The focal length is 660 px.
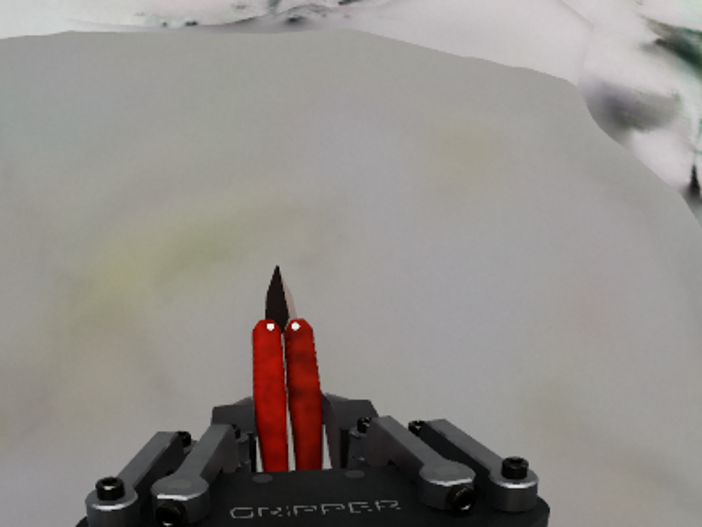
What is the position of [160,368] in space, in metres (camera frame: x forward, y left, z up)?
(0.290, 0.088, -0.048)

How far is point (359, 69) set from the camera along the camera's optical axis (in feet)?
1.555

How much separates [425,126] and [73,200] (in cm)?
22.7

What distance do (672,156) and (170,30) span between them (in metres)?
0.401

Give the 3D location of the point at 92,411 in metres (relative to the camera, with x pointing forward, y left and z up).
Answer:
(0.284, 0.120, -0.068)

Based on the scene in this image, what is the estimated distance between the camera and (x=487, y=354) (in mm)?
323

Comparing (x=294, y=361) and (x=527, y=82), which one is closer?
(x=294, y=361)

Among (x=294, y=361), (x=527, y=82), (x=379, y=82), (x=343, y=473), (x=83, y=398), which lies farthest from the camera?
(x=527, y=82)

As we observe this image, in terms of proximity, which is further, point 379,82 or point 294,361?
point 379,82

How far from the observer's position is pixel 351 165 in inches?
15.02

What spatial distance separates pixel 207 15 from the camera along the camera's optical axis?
0.517 meters

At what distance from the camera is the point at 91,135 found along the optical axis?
0.395 meters

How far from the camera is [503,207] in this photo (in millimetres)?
383

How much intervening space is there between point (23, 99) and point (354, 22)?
27.7 cm

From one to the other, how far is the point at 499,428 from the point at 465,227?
0.119 m

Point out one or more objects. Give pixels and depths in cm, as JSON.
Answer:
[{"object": "red thread scissors", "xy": [274, 370], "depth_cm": 22.3}]

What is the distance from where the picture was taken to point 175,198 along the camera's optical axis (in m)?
0.340

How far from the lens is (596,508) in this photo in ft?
0.931
